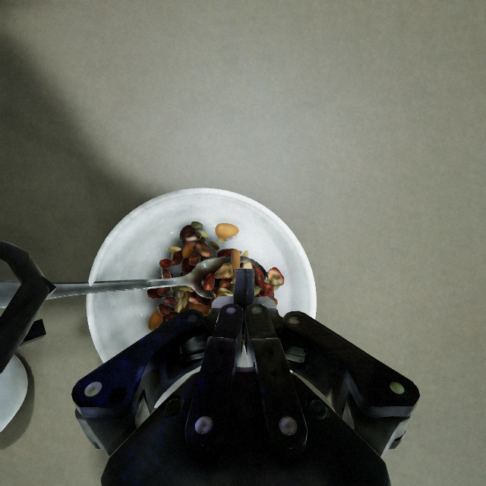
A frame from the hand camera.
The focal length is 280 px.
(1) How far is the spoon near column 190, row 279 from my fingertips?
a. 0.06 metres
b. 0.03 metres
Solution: a.
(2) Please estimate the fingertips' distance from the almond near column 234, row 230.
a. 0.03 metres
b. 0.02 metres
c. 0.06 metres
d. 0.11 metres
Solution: c.
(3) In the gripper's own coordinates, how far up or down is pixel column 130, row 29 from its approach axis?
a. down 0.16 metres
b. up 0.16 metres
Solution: b.
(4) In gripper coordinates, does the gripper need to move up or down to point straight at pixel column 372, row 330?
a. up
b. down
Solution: b.
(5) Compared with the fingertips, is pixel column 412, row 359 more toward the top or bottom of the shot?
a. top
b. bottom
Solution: b.
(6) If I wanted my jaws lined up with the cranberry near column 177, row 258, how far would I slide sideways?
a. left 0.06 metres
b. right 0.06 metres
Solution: a.
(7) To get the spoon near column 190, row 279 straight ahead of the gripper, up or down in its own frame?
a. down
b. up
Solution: a.
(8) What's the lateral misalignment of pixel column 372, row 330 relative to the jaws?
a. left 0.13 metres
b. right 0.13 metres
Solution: b.
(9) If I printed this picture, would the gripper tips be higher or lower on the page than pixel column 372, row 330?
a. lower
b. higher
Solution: b.
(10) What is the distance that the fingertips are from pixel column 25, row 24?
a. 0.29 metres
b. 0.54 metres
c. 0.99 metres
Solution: a.
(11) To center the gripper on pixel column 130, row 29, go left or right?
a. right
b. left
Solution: b.
